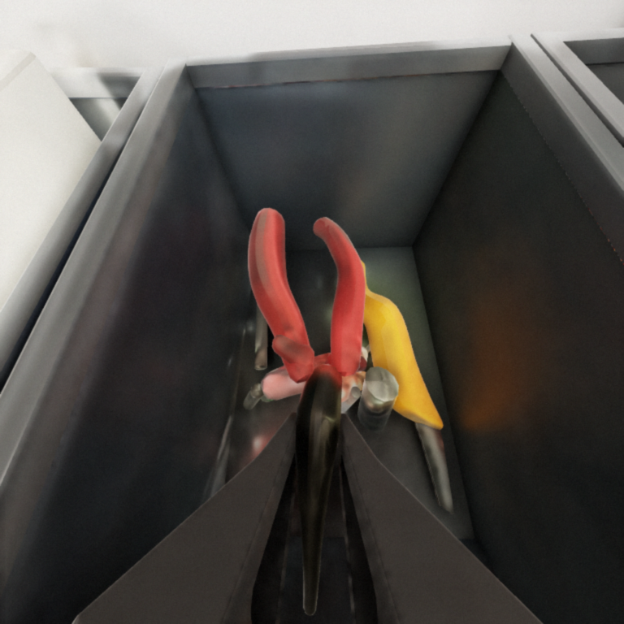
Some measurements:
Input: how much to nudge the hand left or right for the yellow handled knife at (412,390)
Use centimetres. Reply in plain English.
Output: In the left-right direction, the yellow handled knife is displaced from the claw by 5.2cm right.
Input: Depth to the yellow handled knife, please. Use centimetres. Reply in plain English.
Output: The yellow handled knife has a depth from the camera of 13.7cm.
